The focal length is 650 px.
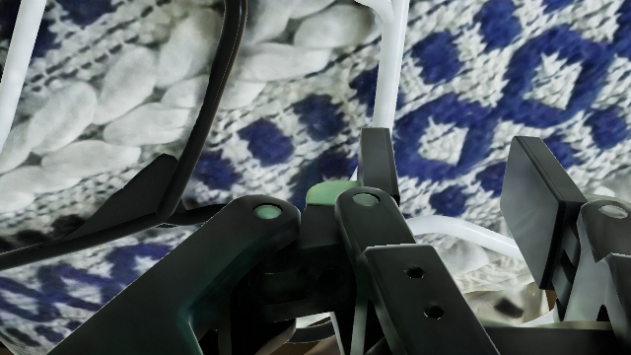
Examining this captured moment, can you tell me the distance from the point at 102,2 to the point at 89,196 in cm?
7.7

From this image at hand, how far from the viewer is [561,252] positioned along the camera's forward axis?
134 mm

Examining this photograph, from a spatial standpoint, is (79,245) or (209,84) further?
(79,245)

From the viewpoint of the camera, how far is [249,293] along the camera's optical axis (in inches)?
4.83

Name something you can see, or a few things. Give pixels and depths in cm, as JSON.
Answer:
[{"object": "black coat hanger", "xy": [151, 200], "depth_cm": 23.7}, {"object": "white coat hanger", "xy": [384, 106], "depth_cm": 20.4}]

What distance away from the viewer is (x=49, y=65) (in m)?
0.206

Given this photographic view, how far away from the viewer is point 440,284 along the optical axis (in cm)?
9.3

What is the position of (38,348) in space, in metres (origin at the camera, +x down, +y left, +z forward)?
(0.091, 0.147, 0.347)

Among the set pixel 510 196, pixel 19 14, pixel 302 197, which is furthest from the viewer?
pixel 302 197

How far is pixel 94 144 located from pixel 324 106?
0.254 ft

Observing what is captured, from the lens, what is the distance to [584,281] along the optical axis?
11.4cm

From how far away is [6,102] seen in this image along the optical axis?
0.678 ft

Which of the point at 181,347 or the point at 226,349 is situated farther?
the point at 226,349

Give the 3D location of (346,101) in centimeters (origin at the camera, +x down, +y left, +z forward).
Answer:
(-2.5, -1.0, 21.5)

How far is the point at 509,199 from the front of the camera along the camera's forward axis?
164mm

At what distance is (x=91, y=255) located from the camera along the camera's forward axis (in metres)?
0.265

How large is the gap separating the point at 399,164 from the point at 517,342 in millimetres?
146

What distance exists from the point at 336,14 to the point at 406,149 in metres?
0.061
